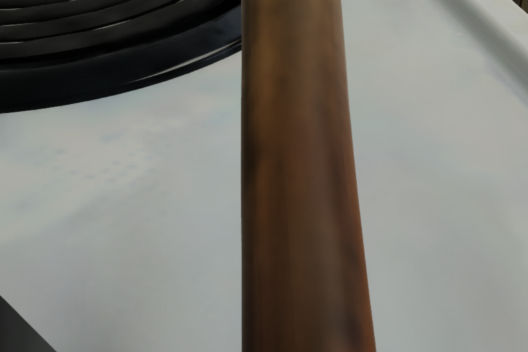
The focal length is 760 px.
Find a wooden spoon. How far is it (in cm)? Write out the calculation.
Location: (293, 174)
Edges: (241, 248), (364, 248)
Span in the image = 364 - 241 = 123 px
True span ≈ 1.3 cm
Depth = focal length * true span / span in the image = 760 * 1.3 / 123 = 8.0 cm
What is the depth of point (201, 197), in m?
0.20
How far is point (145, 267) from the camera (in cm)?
17.8
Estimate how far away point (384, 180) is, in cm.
20.4
